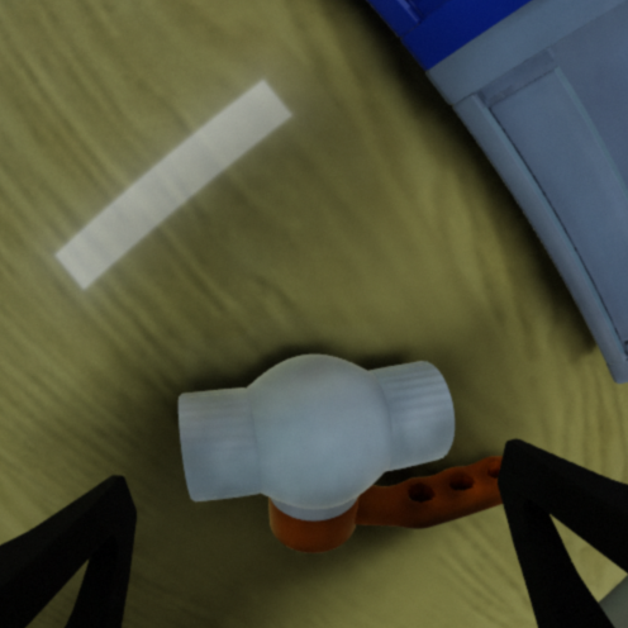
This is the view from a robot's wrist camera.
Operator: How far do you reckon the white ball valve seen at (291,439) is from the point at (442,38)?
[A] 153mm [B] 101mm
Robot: [B] 101mm
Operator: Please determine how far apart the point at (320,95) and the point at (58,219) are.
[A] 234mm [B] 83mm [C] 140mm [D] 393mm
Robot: [B] 83mm
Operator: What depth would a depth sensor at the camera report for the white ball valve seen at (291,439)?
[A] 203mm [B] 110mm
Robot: [B] 110mm
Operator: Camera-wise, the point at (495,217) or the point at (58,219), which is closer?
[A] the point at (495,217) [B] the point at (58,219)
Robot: [B] the point at (58,219)
